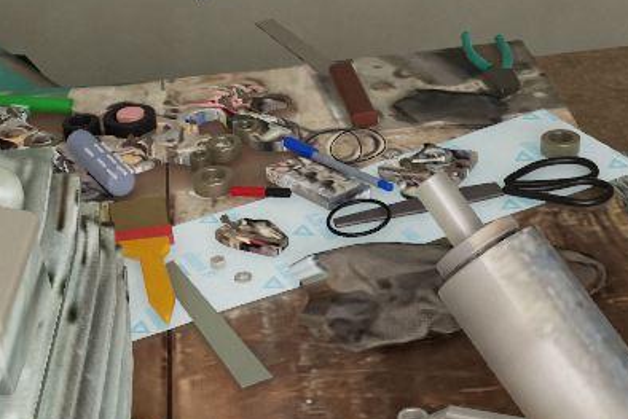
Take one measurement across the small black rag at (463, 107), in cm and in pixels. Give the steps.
True size ≈ 11.0 cm
Edge pixels: (392, 107), (506, 107)
Size in the image = 506 - 392 = 114 px
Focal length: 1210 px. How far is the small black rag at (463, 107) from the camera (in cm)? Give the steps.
Distance from the camera = focal length * true size / size in the image = 1210 * 11.0 / 114 = 116.8 cm
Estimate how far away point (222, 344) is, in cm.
89.3
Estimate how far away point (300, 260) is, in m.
0.946
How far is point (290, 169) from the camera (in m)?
1.082
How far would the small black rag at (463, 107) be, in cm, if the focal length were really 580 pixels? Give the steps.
Distance from the camera = focal length * true size / size in the image = 580 * 11.0 / 114 = 56.0 cm
